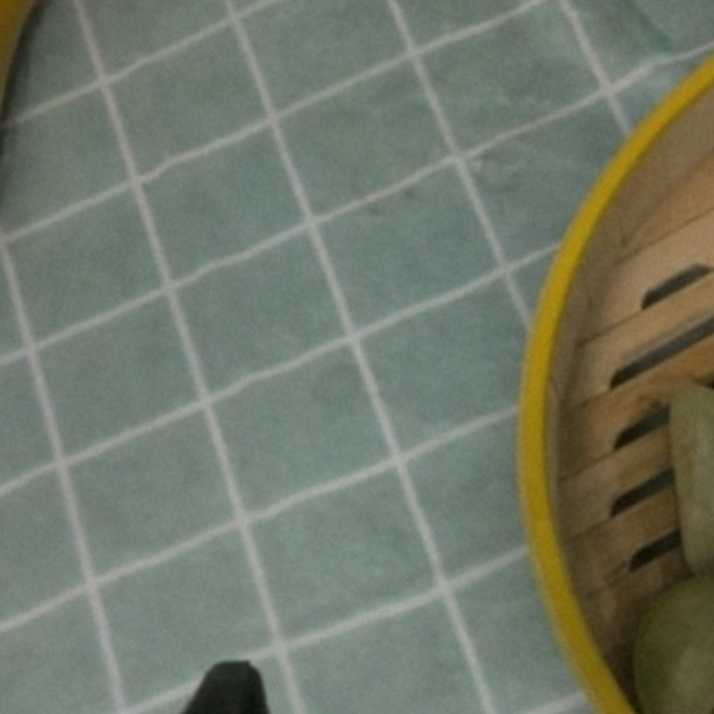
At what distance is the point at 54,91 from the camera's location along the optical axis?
0.38 metres

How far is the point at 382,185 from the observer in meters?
0.34

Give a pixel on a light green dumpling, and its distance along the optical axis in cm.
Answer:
[702, 418], 24.4 cm

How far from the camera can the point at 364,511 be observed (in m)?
0.31

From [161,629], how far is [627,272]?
0.16 meters

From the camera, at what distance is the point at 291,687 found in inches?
11.69

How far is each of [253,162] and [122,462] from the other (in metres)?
0.10

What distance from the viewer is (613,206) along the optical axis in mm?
258

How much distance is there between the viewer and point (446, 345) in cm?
31.6

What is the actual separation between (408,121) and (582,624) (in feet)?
0.59

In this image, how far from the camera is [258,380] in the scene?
1.080ft

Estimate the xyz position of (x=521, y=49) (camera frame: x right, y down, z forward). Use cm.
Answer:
(4.9, -9.1, 34.0)

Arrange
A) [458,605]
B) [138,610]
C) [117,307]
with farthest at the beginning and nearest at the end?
1. [117,307]
2. [138,610]
3. [458,605]

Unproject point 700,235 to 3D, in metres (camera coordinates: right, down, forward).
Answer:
(0.086, -0.030, 0.278)

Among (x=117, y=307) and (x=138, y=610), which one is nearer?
(x=138, y=610)

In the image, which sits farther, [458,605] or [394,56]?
[394,56]

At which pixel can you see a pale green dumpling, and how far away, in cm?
(706, 660), 22.8 cm

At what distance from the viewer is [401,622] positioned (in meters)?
0.29

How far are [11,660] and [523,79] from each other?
0.23m
